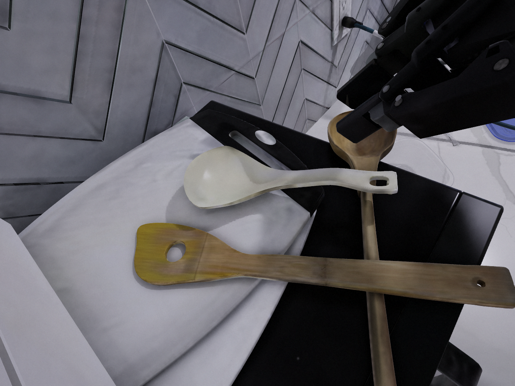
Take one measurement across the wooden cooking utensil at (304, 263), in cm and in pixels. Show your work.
Real size ≈ 29.4 cm
Edges: (135, 252), (511, 277)
Size in the image = √((511 - 135)² + (277 - 252)²) = 377 px
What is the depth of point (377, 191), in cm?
24.0
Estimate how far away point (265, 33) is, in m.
0.545
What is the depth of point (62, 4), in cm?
30.8
